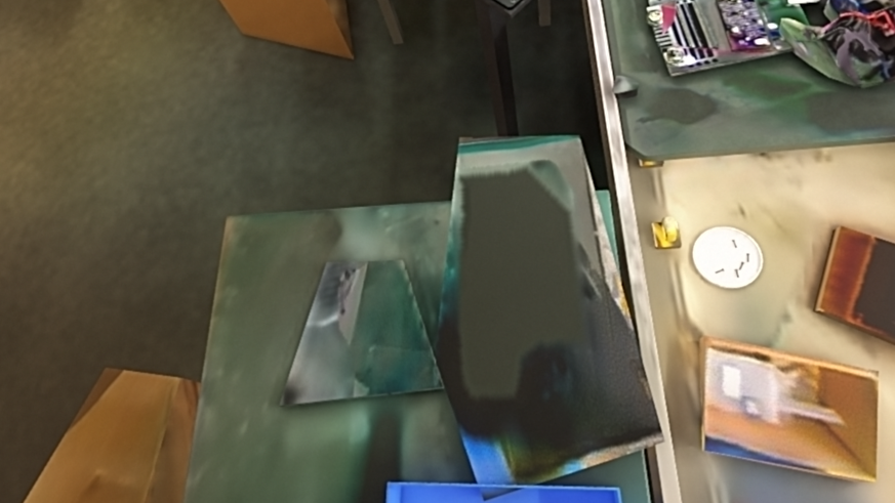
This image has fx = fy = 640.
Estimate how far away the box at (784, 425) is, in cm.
87.8
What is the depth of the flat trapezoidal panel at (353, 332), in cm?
103.1
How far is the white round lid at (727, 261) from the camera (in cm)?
106.7
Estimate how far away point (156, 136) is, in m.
2.304
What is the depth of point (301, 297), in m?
1.092
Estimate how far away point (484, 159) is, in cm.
105.8
